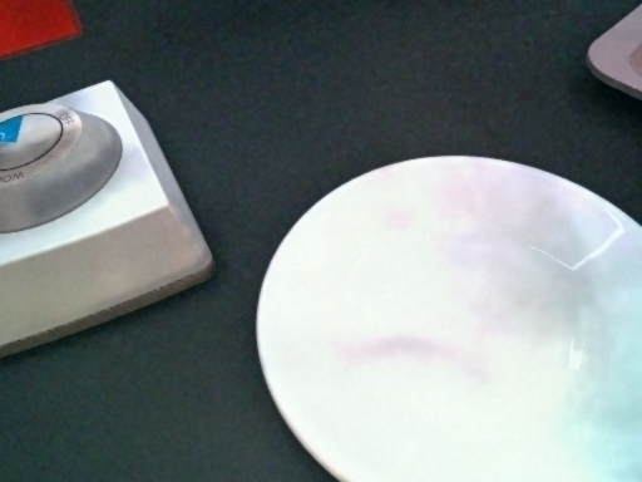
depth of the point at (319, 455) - 11 cm
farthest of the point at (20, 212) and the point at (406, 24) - the point at (406, 24)
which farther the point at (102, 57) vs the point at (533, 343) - the point at (102, 57)
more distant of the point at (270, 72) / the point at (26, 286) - the point at (270, 72)
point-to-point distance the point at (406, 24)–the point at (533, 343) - 16 cm
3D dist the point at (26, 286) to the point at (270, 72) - 13 cm
